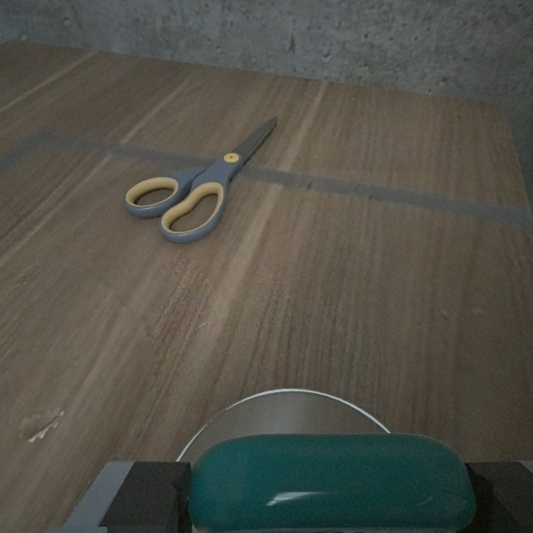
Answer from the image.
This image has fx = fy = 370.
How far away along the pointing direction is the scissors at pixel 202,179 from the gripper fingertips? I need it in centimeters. It's 25.8 centimeters.
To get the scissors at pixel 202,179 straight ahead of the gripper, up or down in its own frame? You'd move up.
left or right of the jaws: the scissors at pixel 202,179 It's left for the scissors at pixel 202,179.
